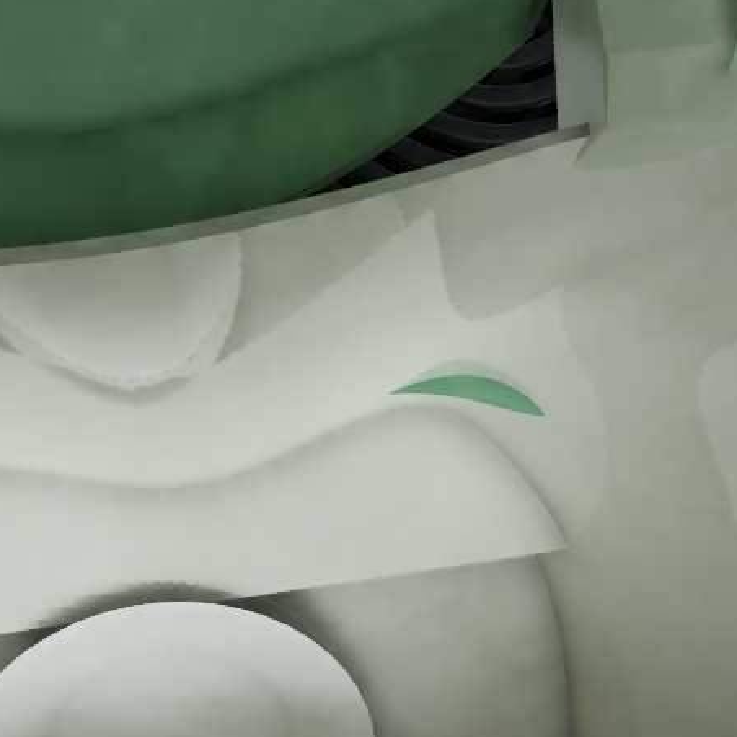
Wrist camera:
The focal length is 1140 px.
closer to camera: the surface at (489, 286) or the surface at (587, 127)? The surface at (587, 127), by the look of it.
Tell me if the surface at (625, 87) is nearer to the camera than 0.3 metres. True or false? True
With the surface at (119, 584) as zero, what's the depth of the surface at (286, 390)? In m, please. Roughly -0.085 metres.
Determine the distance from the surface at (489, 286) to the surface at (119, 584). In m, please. Somewhere around 0.161 metres.
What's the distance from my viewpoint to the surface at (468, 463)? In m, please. 0.330 metres.
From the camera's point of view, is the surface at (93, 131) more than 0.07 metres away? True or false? True
